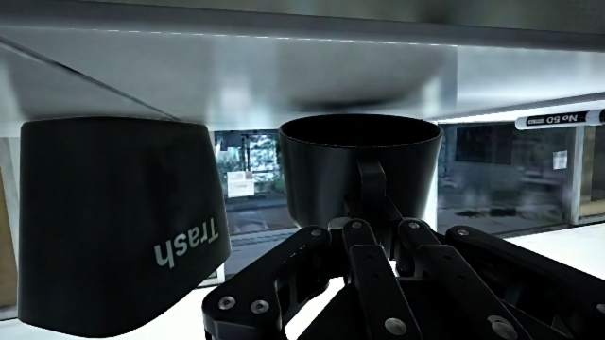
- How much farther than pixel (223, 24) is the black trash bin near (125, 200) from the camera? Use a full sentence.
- Seen from the camera, the black trash bin near (125, 200) lies further off than pixel (223, 24) by about 15.3 centimeters.
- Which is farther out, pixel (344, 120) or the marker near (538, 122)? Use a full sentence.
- Between pixel (344, 120) and the marker near (538, 122), the one lying at greater depth is the marker near (538, 122).
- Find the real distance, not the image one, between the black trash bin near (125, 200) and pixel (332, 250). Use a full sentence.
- A string stretched from the black trash bin near (125, 200) to pixel (332, 250) would measure 19.0 centimeters.
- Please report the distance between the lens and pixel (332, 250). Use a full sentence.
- Relative to the camera, pixel (332, 250) sits at a depth of 11.4 centimeters.
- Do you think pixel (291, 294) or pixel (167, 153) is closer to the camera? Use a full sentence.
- When pixel (291, 294) and pixel (167, 153) are compared by distance to the camera, the closer is pixel (291, 294).
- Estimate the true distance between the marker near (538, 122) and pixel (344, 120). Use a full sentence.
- The actual distance between the marker near (538, 122) and pixel (344, 120) is close to 26.6 centimeters.
